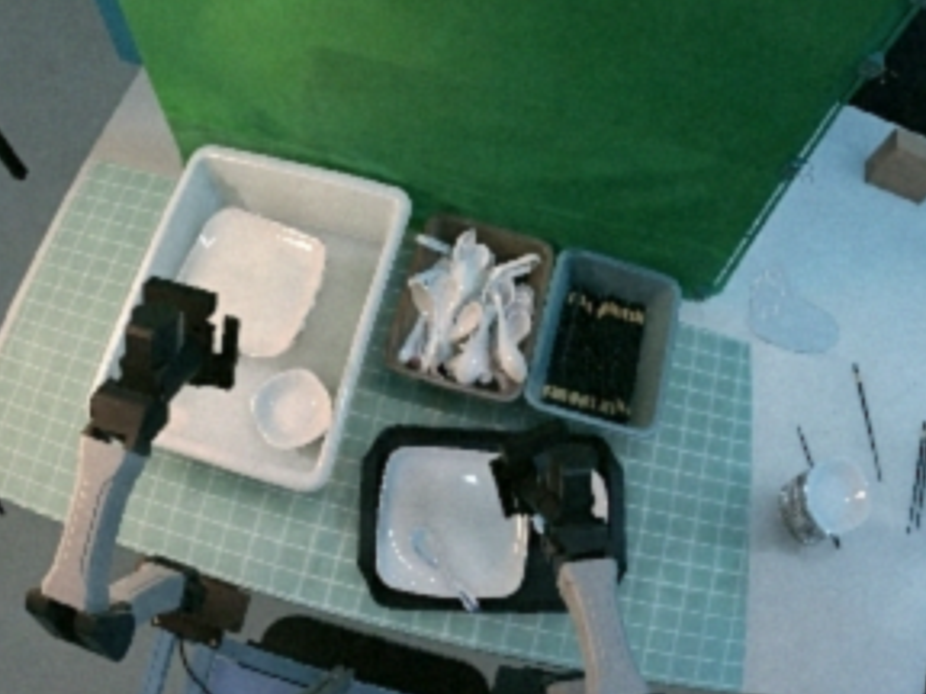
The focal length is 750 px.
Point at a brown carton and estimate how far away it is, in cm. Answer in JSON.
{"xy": [908, 178], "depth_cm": 151.1}
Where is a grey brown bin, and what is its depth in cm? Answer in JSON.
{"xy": [499, 242], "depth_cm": 130.7}
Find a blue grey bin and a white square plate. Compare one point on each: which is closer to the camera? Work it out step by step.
Blue grey bin: at (577, 271), depth ≈ 133.6 cm
White square plate: at (429, 496), depth ≈ 119.1 cm
Depths: 119.1 < 133.6
Closer to the camera: white square plate
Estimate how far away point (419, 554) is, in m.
1.143
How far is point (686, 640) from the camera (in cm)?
116.8
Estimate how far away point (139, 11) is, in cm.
96.3
